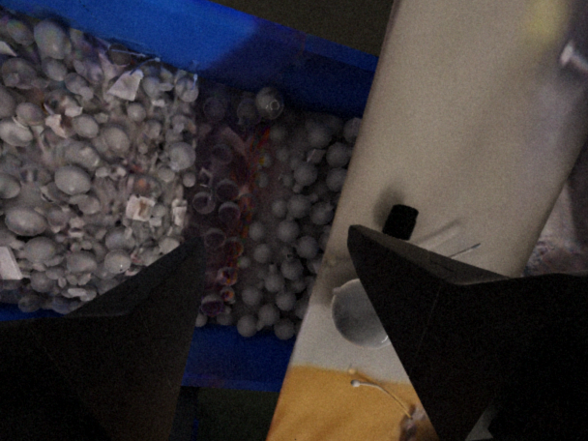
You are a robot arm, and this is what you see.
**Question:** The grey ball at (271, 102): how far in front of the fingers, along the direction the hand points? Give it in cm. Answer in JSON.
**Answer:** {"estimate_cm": 28.3}

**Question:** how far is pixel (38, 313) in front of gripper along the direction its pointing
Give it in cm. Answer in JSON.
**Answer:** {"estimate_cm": 20.3}

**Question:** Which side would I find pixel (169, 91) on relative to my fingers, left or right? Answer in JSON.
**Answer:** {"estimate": "left"}

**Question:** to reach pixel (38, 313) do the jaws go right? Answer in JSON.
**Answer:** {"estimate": false}

